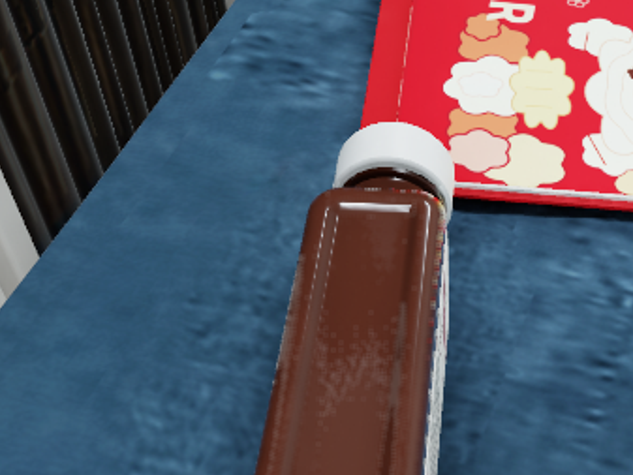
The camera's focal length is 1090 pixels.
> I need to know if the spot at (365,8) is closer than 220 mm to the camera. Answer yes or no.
no
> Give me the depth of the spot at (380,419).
approx. 245 mm
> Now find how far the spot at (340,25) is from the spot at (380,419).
approx. 243 mm
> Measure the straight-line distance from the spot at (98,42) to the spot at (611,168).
approx. 386 mm
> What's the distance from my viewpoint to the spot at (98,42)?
approx. 663 mm
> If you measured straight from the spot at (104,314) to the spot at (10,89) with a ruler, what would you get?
approx. 218 mm
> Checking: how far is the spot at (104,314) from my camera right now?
approx. 355 mm
